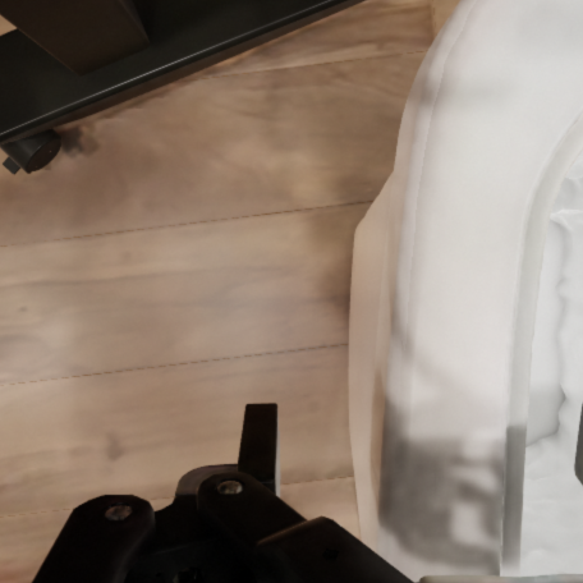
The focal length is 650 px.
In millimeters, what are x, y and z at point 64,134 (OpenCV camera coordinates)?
(-242, -166, 698)

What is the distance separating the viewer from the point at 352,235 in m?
0.70

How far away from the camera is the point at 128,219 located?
2.308 ft

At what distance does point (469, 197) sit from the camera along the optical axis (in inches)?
5.27

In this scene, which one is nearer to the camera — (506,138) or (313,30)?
(506,138)

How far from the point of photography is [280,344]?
0.71 m

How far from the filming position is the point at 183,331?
0.71 meters

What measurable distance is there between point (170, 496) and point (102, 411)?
123 mm

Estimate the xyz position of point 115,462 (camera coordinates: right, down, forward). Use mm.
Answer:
(-198, 192, 721)

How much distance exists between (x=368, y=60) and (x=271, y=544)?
2.185 ft

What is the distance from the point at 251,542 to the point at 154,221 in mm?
631

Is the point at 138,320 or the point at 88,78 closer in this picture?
the point at 88,78

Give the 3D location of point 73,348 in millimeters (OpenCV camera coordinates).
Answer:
(-241, 63, 713)

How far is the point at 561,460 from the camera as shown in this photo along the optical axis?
0.65 metres

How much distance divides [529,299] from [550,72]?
1.94 inches

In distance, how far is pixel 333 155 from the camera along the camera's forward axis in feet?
2.29

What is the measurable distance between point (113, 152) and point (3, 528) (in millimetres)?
440

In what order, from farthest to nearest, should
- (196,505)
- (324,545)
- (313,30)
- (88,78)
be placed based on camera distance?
(313,30), (88,78), (196,505), (324,545)

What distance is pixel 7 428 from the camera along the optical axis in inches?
28.31

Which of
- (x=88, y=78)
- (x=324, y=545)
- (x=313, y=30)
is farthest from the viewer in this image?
(x=313, y=30)

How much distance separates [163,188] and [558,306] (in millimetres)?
444

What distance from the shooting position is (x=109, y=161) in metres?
0.70
